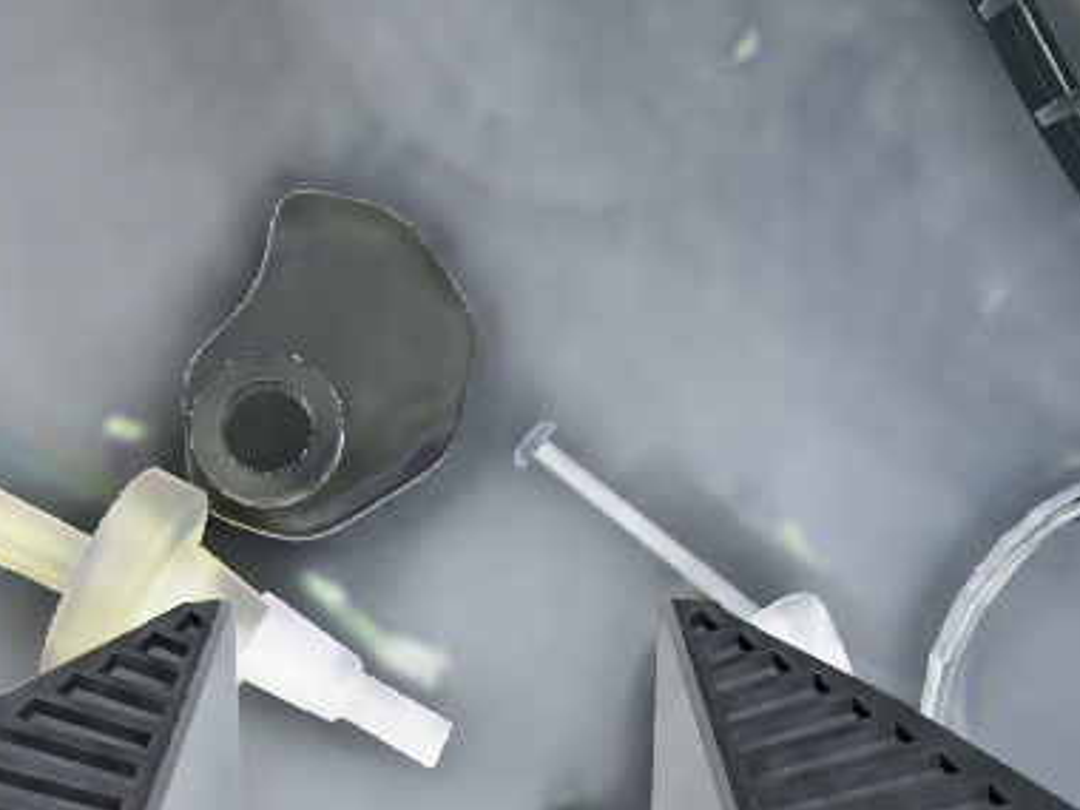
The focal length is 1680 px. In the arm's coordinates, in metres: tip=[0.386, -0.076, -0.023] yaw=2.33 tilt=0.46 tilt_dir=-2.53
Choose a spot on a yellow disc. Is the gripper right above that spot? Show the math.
Yellow disc: pixel (117, 569)
Spot straight below the gripper: (425, 720)
Gap right in the picture ≈ -0.035 m
Gap up in the picture ≈ 0.017 m
Picture right, in the arm's axes = (cos(yaw), sin(yaw)) = (cos(2.33), sin(2.33)) = (-0.688, 0.725)
Picture up, in the arm's axes = (-sin(yaw), cos(yaw)) = (-0.725, -0.688)
Move = gap right × picture right + gap up × picture up = -0.035 × (-0.688, 0.725) + 0.017 × (-0.725, -0.688) = (0.012, -0.037) m
Goal = tip + move = (0.386, -0.076) + (0.012, -0.037) = (0.398, -0.113) m
Distance to move = √(0.012² + (-0.037)²) = 0.039 m
Lined up (within 0.02 m)? 0.039 ≥ 0.02, so no
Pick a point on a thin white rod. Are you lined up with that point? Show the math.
Thin white rod: pixel (578, 478)
Spot straight below the gripper: (425, 720)
Gap right in the picture ≈ 0.020 m
Gap up in the picture ≈ 0.030 m
Picture right, in the arm's axes = (cos(yaw), sin(yaw)) = (cos(2.33), sin(2.33)) = (-0.688, 0.725)
Picture up, in the arm's axes = (-sin(yaw), cos(yaw)) = (-0.725, -0.688)
Move = gap right × picture right + gap up × picture up = 0.020 × (-0.688, 0.725) + 0.030 × (-0.725, -0.688) = (-0.036, -0.006) m
Goal = tip + move = (0.386, -0.076) + (-0.036, -0.006) = (0.350, -0.082) m
Distance to move = √((-0.036)² + (-0.006)²) = 0.036 m
Lined up (within 0.02 m)? 0.036 ≥ 0.02, so no
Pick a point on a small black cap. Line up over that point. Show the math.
Small black cap: pixel (308, 345)
Spot straight below the gripper: (425, 720)
Gap right in the picture ≈ -0.015 m
Gap up in the picture ≈ 0.046 m
Picture right, in the arm's axes = (cos(yaw), sin(yaw)) = (cos(2.33), sin(2.33)) = (-0.688, 0.725)
Picture up, in the arm's axes = (-sin(yaw), cos(yaw)) = (-0.725, -0.688)
Move = gap right × picture right + gap up × picture up = -0.015 × (-0.688, 0.725) + 0.046 × (-0.725, -0.688) = (-0.023, -0.043) m
Goal = tip + move = (0.386, -0.076) + (-0.023, -0.043) = (0.363, -0.119) m
Distance to move = √((-0.023)² + (-0.043)²) = 0.049 m
Lined up before the move (within 0.02 m)? 0.049 ≥ 0.02, so no
